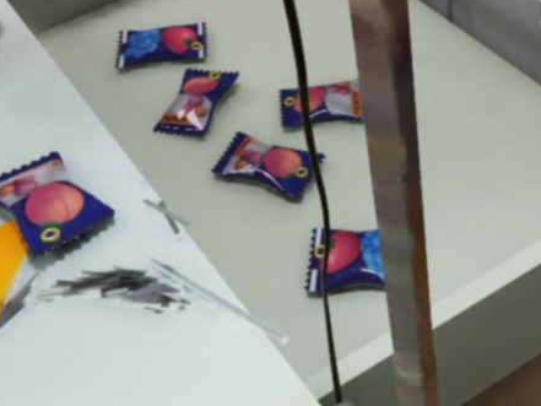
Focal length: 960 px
Which is more close to camera, the blue packet seen at column 37, row 212 or the candy packet seen at column 184, row 48?

the blue packet

Which is more close to camera, point column 328, row 82 or point column 96, row 249?

point column 96, row 249

Which is more close to camera, point column 185, row 344 or point column 367, row 231?

point column 185, row 344

Which is more close to camera, point column 303, row 36 or point column 241, row 152?

point column 241, row 152

Is distance camera to point column 459, row 253 smaller than 70 centimeters? Reply YES or NO.

YES

Not the pixel distance, the real one: how far is the blue packet seen at column 37, row 212 from the candy packet seen at column 184, row 48? Roughly is fine.

26 centimeters

